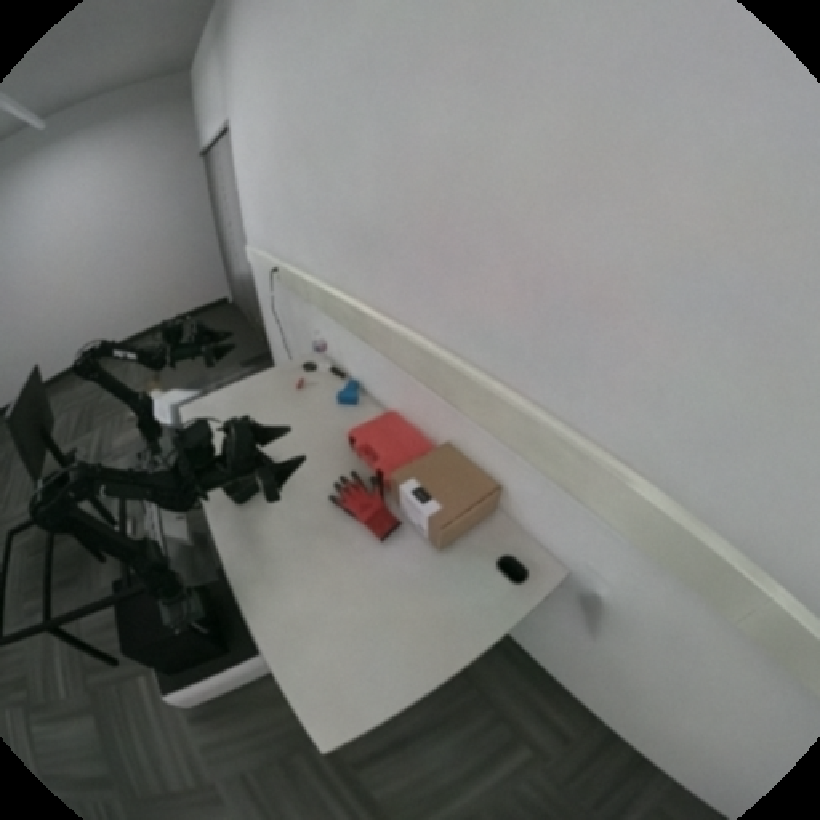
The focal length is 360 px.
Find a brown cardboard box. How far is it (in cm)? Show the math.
Pixel: (446, 479)
Edges: (417, 458), (475, 526)
Size in pixels = √((475 - 417)² + (526 - 458)²) = 89 px
Real size ≈ 26.2 cm
Depth = focal length × real size / size in pixels = 360 × 26.2 / 89 = 106.0 cm
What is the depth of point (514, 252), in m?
0.627
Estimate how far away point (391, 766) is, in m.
0.914
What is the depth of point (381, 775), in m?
0.879
